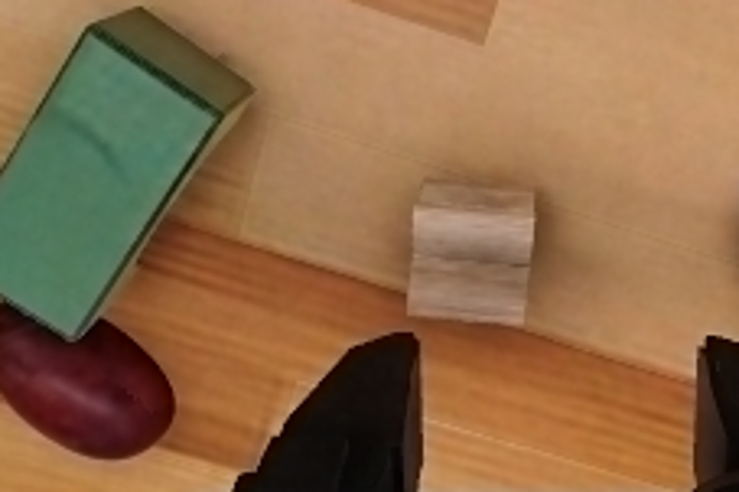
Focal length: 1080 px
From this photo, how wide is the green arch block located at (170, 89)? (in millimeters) About 30 millimeters, judging by the image.
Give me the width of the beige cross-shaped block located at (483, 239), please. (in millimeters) It measures about 25 millimeters.
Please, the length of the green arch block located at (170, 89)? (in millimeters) 65 millimeters end to end.
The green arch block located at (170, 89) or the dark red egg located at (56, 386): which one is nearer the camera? The green arch block is nearer.
